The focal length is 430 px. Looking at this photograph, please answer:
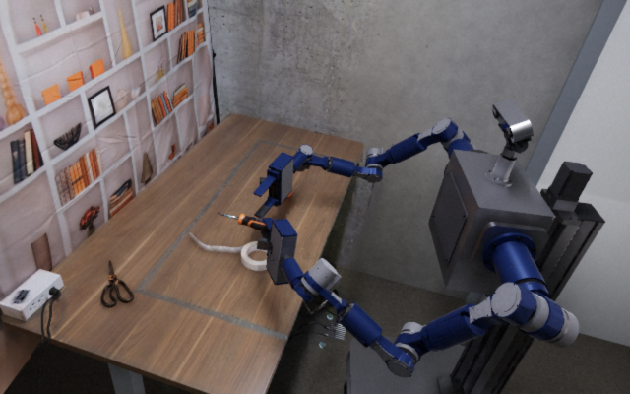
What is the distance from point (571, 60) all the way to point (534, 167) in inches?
19.36

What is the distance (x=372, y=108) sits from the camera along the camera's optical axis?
2.12 metres

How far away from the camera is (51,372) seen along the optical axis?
192.9cm

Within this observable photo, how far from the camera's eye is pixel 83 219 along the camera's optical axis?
1.35 m

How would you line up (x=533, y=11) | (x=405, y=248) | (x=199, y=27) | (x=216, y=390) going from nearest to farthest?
(x=216, y=390) < (x=533, y=11) < (x=199, y=27) < (x=405, y=248)

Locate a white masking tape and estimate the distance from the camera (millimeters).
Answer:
(260, 266), 1377 millimeters

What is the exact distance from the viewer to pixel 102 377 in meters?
1.94

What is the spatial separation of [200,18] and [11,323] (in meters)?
1.38

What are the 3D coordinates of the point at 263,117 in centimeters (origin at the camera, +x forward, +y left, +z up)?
(229.8, 27.5, 42.1)

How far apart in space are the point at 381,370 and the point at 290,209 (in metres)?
0.74

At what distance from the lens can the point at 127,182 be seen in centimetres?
154.4

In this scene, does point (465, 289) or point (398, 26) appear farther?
point (398, 26)

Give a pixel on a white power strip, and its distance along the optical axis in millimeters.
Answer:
(39, 294), 1160 millimeters

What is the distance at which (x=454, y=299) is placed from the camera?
8.477 ft

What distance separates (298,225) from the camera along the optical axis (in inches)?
63.16

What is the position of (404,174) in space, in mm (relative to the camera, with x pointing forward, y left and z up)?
(2264, -467, 116)

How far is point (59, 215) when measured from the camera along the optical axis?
1.24 metres

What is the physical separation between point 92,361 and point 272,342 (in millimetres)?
1280

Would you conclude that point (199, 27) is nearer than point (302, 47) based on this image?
Yes

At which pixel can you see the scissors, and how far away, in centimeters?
(111, 272), 129.9 centimeters
